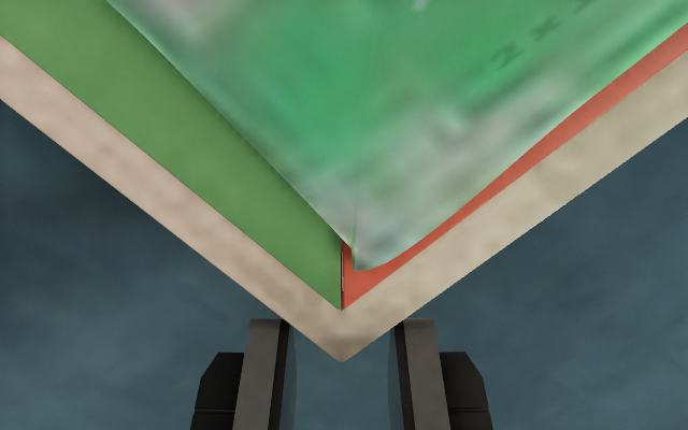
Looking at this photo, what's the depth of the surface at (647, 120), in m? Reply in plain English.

Somewhere near 0.092 m.

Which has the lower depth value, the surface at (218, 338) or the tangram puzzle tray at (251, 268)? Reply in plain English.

The tangram puzzle tray at (251, 268) is closer to the camera.

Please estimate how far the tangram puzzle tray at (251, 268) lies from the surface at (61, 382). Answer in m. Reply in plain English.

About 0.105 m, straight-line.

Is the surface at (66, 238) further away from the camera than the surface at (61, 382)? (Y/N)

N

